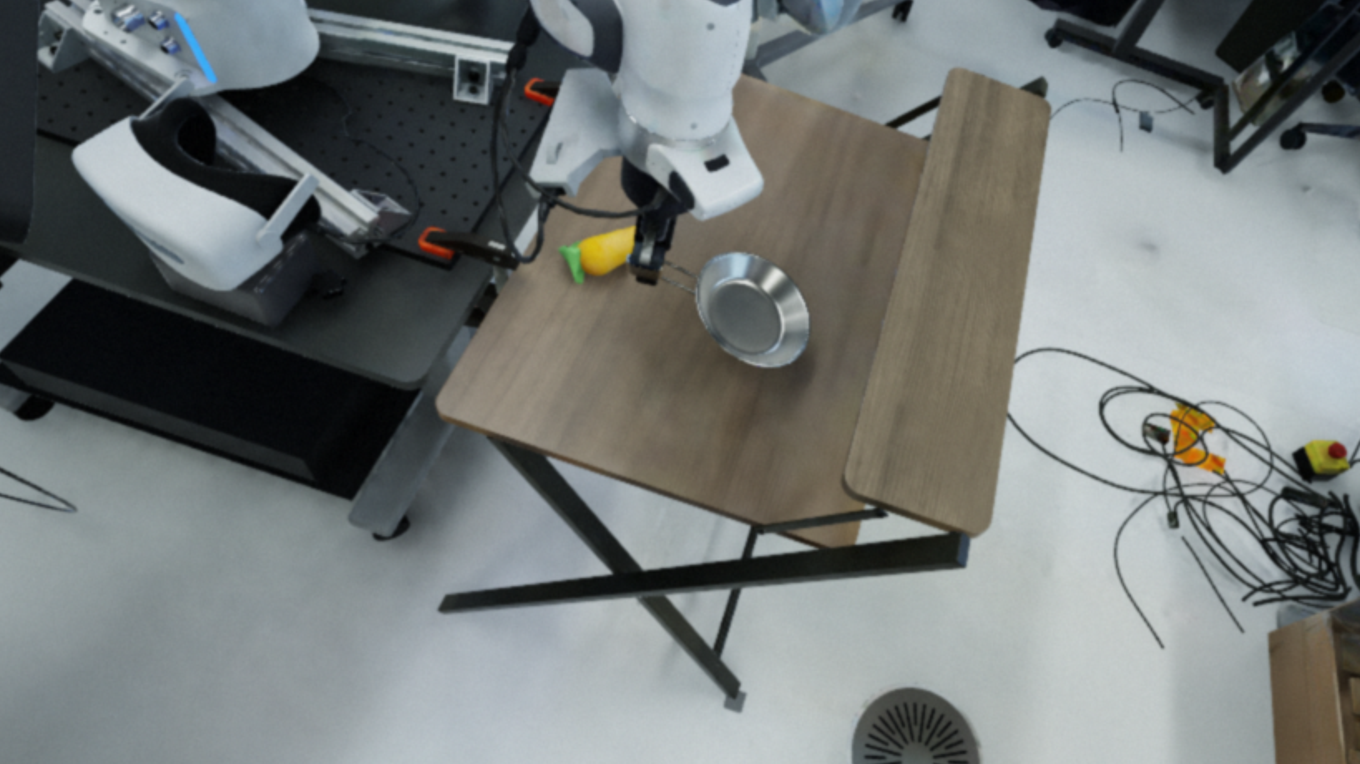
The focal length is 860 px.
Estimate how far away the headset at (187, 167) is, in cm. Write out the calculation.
Physical span ≈ 16.8 cm
Endpoints: (136, 116), (275, 255)
Span in the image = √((275 - 136)² + (255 - 116)²) = 197 px
Depth = focal length · physical span / span in the image = 860 · 16.8 / 197 = 73.3 cm
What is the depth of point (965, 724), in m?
1.504
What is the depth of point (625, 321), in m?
0.951
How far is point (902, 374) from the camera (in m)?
0.833
